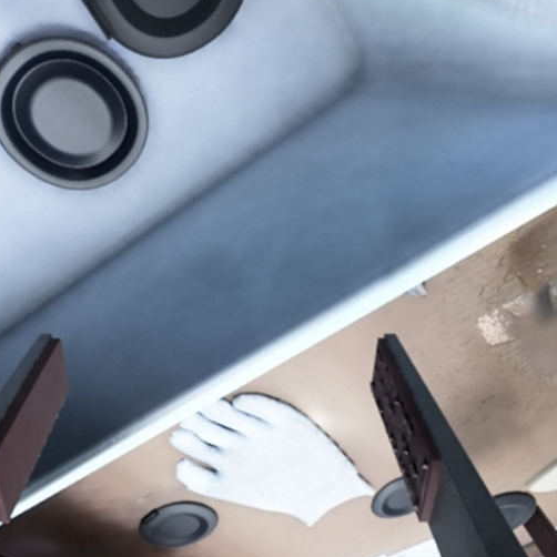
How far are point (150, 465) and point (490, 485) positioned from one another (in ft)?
1.109

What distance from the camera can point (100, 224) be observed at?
290 millimetres

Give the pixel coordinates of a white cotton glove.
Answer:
(250, 474)

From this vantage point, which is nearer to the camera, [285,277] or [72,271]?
[285,277]

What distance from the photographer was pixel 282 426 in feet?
1.371

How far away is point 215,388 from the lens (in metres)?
0.219

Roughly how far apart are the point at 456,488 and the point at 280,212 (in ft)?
0.523

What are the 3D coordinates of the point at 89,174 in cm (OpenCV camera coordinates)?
(-8.9, -4.9, 26.9)

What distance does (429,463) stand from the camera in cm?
12.6

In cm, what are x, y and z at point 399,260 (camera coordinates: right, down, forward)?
(4.3, -0.6, 21.0)

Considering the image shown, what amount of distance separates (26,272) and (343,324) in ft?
0.577

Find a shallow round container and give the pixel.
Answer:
(59,91)

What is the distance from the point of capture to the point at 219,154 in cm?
28.6

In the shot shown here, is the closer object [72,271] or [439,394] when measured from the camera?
[72,271]

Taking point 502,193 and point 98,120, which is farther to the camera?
point 98,120

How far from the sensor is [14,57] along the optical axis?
0.759 feet

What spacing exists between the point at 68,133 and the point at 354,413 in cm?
29.6

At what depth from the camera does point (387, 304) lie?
386 millimetres

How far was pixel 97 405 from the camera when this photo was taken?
9.23 inches
